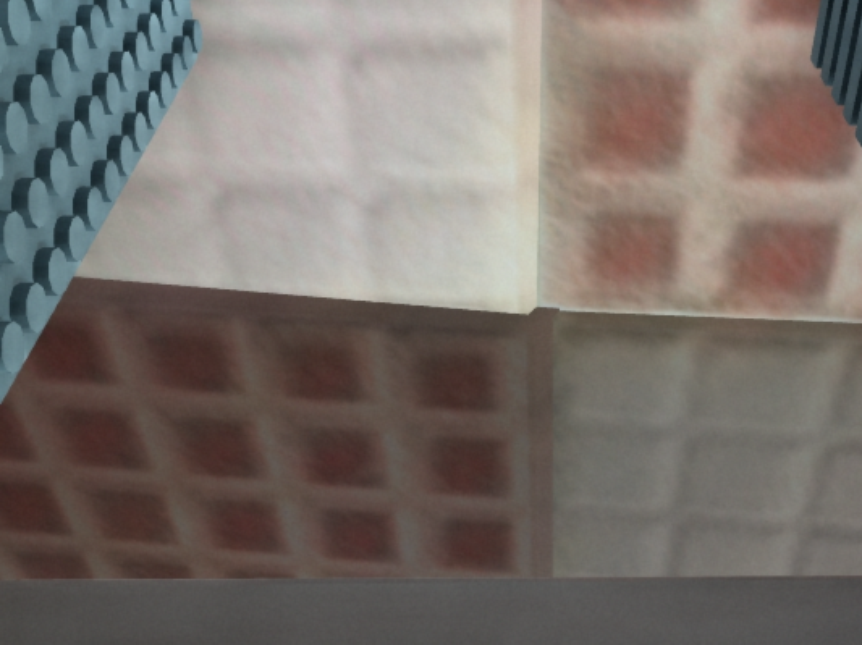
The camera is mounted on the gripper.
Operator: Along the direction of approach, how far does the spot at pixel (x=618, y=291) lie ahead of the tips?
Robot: Approx. 2.1 centimeters
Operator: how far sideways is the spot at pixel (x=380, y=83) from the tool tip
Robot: Left: 1.6 centimeters
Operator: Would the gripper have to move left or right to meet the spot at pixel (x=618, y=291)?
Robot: Right
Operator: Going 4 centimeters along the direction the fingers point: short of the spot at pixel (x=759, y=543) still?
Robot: No
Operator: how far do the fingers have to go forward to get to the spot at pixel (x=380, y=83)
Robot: Approx. 2.2 centimeters
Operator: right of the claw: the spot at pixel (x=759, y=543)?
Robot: Yes
